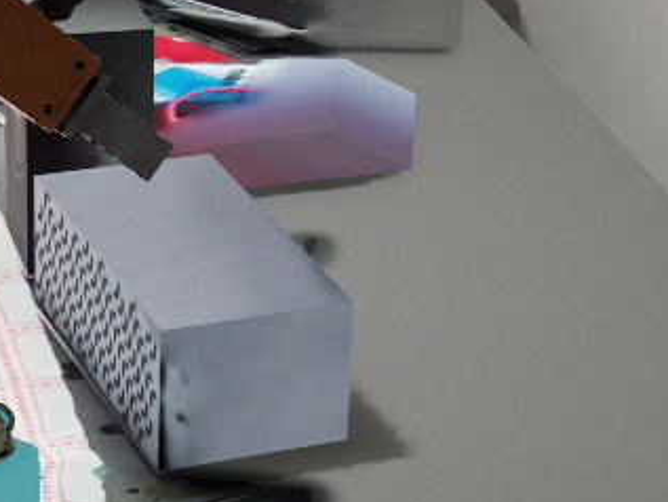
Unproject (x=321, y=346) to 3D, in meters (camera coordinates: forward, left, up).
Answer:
(1.591, 0.007, -0.056)

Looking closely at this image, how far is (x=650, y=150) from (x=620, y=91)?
0.084 m

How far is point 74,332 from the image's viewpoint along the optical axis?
1701 mm

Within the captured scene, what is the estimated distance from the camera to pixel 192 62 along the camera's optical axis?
2.101m

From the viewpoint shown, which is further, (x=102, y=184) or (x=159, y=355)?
(x=102, y=184)

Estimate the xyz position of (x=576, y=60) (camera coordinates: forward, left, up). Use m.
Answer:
(2.583, -0.231, 0.181)

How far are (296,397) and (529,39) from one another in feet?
3.828

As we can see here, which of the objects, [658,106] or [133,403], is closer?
[133,403]

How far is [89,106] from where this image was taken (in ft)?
4.431

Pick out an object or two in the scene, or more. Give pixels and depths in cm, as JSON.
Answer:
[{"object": "grey box", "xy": [161, 319], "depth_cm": 155.5}]

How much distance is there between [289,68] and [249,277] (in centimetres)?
48.1

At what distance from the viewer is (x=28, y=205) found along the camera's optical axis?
179.5cm

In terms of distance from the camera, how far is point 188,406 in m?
1.570

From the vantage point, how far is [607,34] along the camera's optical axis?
249.8 cm

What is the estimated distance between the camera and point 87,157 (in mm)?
1793

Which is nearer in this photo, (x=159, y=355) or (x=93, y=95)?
(x=93, y=95)

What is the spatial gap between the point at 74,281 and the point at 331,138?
0.329 m

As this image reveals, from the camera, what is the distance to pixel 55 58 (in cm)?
132.3
